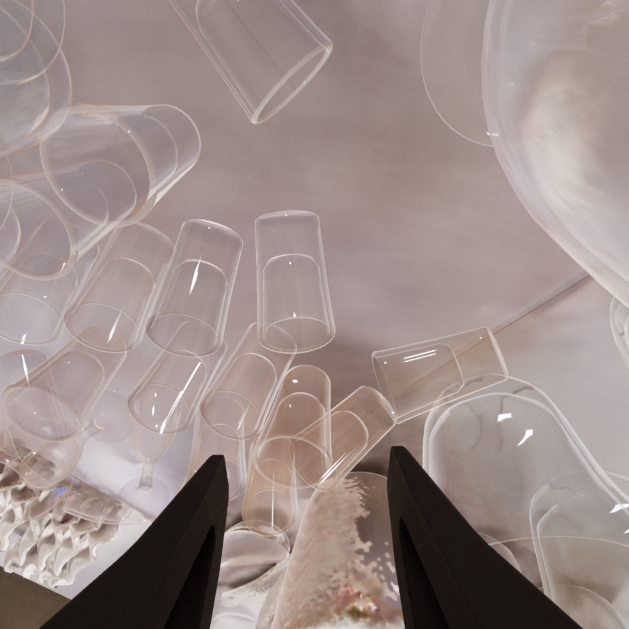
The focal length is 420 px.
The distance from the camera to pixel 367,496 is 22.9 cm.
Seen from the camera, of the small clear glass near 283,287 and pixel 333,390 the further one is pixel 333,390.
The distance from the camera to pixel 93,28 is 14.6 cm.
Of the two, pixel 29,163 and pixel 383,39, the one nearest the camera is pixel 383,39.
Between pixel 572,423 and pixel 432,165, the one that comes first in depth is pixel 432,165.
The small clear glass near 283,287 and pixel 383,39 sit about 9.0 cm from each other.
